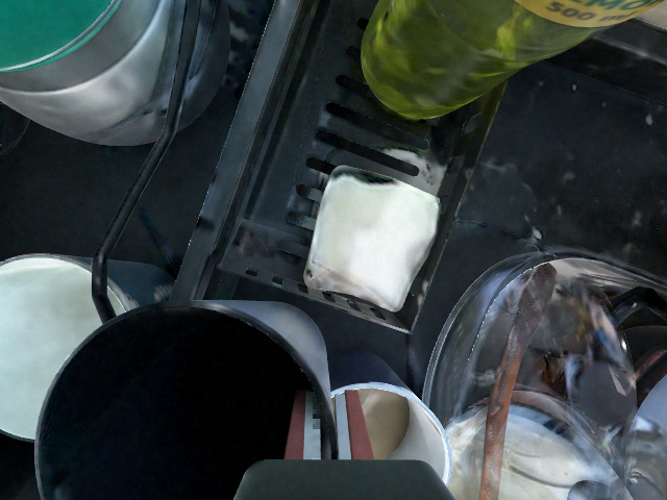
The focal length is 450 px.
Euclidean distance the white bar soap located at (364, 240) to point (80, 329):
21.3 centimeters
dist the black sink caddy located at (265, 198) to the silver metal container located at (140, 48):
8.8 centimeters
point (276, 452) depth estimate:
18.7 centimeters
